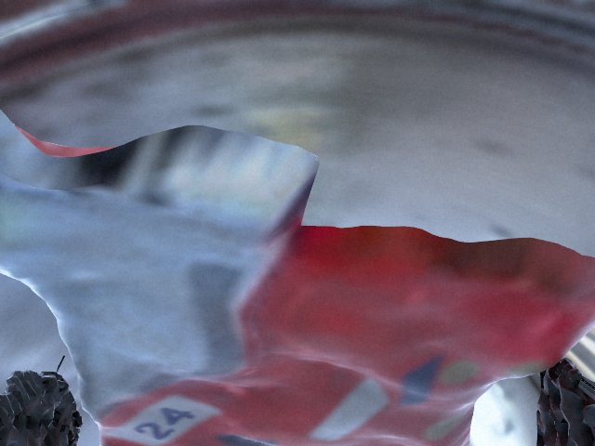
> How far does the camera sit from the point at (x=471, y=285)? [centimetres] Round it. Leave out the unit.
7
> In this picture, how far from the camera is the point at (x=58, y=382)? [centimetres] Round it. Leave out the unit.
9
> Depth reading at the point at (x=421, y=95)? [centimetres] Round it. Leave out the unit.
9
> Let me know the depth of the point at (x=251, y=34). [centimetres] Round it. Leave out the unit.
8
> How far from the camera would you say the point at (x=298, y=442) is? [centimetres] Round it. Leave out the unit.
11
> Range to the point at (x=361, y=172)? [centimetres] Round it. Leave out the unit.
12
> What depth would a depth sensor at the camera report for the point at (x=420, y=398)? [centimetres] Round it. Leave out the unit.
10
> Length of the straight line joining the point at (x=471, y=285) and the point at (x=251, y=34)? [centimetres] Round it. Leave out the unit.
4
